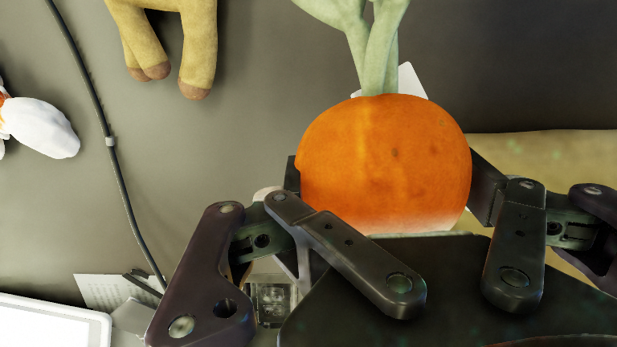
From the camera, how far is the white plush toy at (35, 123) in m? Approx. 0.358 m.
whether the brown plush toy at (135, 24) is farther from the viewer than the point at (361, 250) Yes.
What's the distance to the point at (373, 315) from the camera position in m? Approx. 0.076 m.
